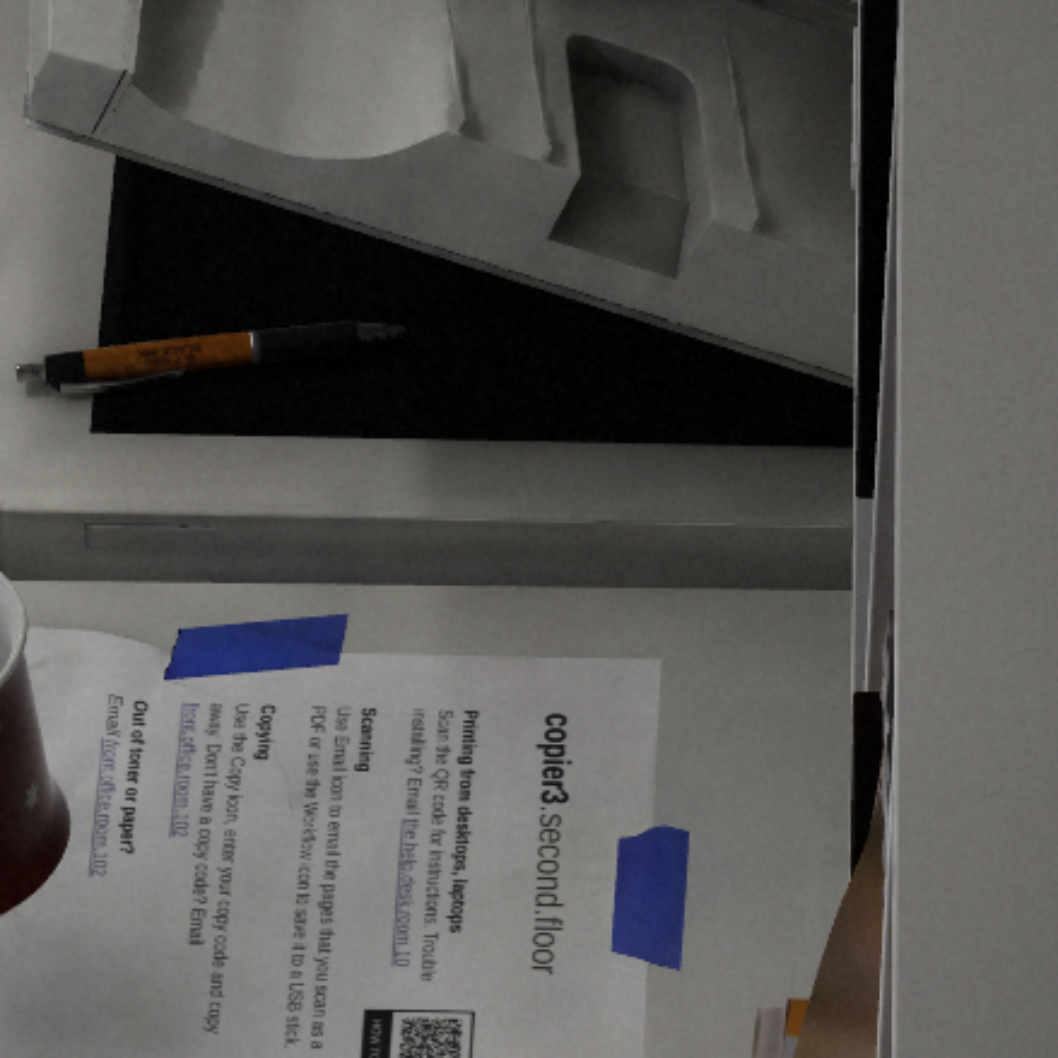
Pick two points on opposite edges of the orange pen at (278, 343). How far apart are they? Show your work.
Physical size ≈ 11.6 cm
Endpoints: (84, 365), (404, 330)
Size in pixels = √((404 − 84)² + (365 − 330)²) = 322 px
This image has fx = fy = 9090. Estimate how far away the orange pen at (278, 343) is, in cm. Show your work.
Depth = focal length × physical size / size in pixels = 9090 × 11.6 / 322 = 327.5 cm
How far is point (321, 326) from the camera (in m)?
3.256
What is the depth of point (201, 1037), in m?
3.070
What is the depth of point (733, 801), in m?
3.126
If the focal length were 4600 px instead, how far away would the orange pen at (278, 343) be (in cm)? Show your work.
Depth = focal length × physical size / size in pixels = 4600 × 11.6 / 322 = 165.7 cm
